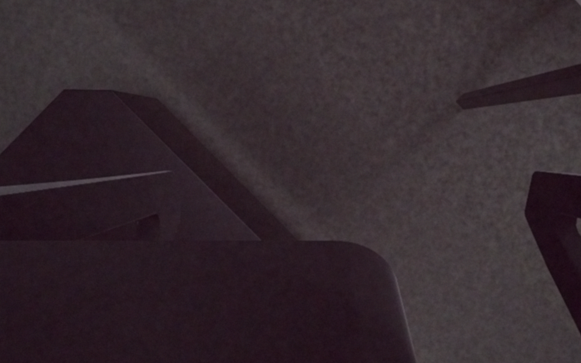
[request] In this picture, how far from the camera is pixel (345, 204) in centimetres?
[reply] About 102.1 cm
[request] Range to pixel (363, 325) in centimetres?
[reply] About 2.9 cm
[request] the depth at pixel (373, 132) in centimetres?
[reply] About 99.4 cm
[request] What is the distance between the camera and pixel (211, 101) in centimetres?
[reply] About 101.5 cm
